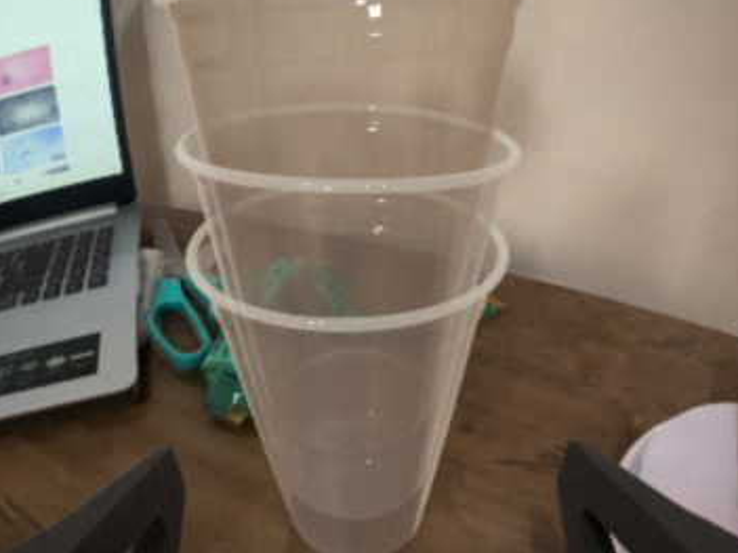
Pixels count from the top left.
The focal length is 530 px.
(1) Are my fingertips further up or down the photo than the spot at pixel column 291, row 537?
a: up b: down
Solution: a
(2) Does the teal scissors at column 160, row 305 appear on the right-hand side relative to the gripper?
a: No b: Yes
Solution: a
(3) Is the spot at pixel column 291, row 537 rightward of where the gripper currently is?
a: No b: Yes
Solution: a
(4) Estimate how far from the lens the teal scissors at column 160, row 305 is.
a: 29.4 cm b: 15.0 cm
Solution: a
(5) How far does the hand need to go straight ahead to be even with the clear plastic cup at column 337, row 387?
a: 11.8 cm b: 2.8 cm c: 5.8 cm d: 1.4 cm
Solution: d
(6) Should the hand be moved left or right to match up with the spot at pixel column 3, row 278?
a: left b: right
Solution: a
